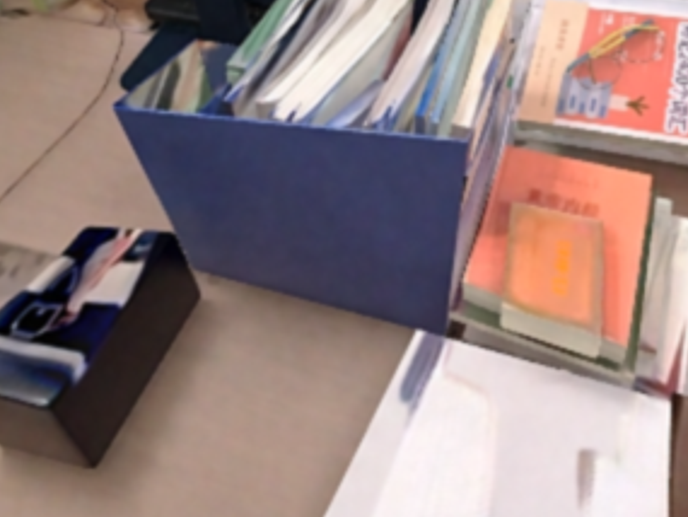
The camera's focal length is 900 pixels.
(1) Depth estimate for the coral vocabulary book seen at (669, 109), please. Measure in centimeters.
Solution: about 92.6 centimeters
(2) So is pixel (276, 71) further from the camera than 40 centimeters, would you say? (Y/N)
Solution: Y
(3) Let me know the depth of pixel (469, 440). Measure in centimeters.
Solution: about 77.3 centimeters
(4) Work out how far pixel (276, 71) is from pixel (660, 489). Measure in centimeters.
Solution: about 49.2 centimeters
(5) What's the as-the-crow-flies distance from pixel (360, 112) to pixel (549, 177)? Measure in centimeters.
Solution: about 22.1 centimeters
